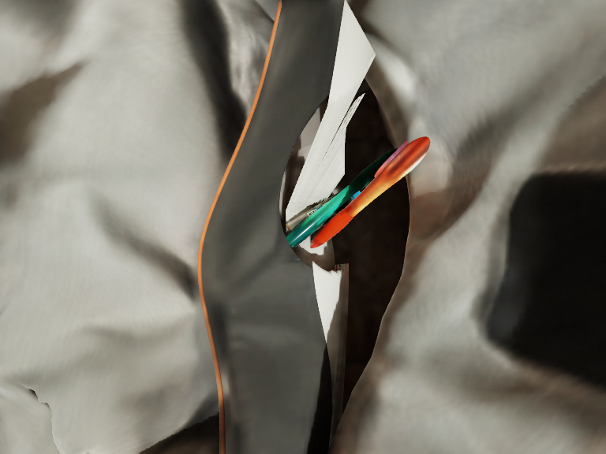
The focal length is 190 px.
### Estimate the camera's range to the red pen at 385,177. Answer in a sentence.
The camera sees the red pen at 385,177 at a depth of 11.8 cm.

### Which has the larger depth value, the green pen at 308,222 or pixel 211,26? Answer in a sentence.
Between the green pen at 308,222 and pixel 211,26, the one lying at greater depth is the green pen at 308,222.

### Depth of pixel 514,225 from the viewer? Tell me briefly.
The distance between the lens and pixel 514,225 is 6.9 cm.

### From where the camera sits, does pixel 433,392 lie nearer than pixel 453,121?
yes

